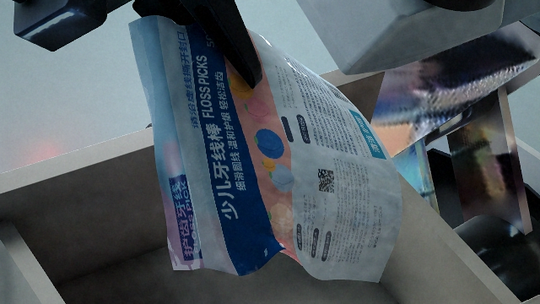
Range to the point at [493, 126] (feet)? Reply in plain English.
The point at [493, 126] appears at a camera distance of 4.6 feet.
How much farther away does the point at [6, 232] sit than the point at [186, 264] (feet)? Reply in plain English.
Relative to the point at [186, 264], the point at [6, 232] is further back by 0.5 feet.
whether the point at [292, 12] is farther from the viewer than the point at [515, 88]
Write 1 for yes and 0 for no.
1
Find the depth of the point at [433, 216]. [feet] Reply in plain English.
The distance from the camera to the point at [433, 216] comes out to 2.7 feet.
